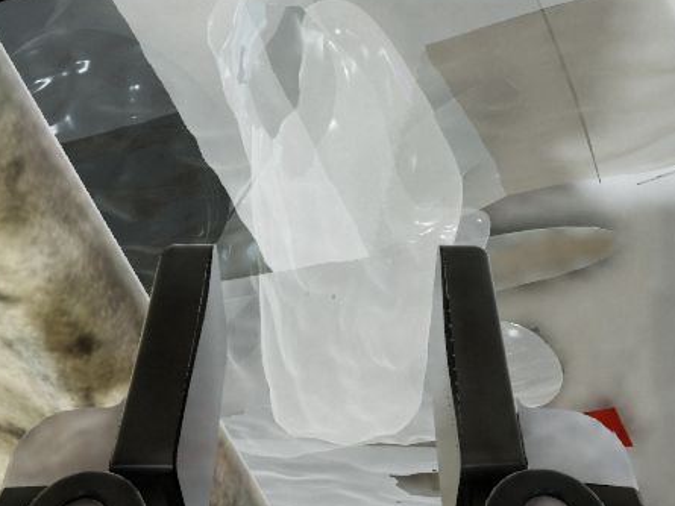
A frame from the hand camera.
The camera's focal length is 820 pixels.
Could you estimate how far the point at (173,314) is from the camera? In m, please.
I'd estimate 0.101 meters.
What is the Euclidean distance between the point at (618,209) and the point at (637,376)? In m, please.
Close to 0.079 meters.
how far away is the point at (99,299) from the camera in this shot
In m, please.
The camera is 0.197 meters from the point at (99,299).
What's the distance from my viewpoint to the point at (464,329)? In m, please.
0.099 meters or so.
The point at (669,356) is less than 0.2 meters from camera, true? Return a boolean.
false
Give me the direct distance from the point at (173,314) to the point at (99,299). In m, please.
Best guess: 0.102 meters.
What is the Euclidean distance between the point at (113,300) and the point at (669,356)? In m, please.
It's about 0.209 meters.
